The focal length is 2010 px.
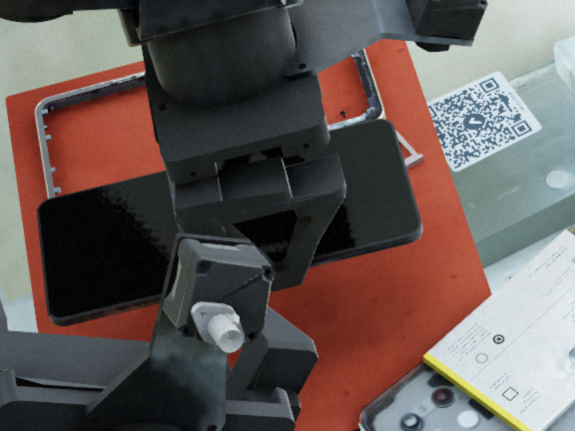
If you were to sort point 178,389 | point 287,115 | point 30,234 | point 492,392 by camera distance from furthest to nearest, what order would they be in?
point 30,234
point 492,392
point 287,115
point 178,389

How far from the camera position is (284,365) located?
69.0 cm

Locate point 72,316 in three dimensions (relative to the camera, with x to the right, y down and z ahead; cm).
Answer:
(-9.1, 4.3, 84.6)

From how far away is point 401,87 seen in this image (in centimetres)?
98.7

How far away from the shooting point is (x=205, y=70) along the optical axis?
2.526 ft

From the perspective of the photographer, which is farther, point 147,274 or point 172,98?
point 147,274

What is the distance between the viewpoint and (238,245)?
2.011 feet

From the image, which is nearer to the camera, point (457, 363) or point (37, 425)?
point (37, 425)

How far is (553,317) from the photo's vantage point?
87.3cm

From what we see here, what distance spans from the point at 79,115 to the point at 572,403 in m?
0.307

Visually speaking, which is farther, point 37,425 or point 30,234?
point 30,234

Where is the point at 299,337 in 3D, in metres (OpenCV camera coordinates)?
(0.004, 0.042, 0.692)

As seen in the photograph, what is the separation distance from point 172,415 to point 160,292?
0.678 feet

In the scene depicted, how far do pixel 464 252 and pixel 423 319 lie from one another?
1.62 inches

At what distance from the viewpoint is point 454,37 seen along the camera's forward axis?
801mm

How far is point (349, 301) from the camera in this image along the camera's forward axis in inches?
35.66

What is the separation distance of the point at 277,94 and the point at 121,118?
236 mm

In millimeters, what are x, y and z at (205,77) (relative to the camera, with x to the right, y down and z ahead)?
(-32, -53, 773)

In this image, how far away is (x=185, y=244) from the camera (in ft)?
1.976

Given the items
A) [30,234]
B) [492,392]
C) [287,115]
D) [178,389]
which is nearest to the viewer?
[178,389]

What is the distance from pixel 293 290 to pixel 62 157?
15.3cm

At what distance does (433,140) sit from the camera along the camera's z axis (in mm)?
961

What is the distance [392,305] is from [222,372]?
0.907 ft
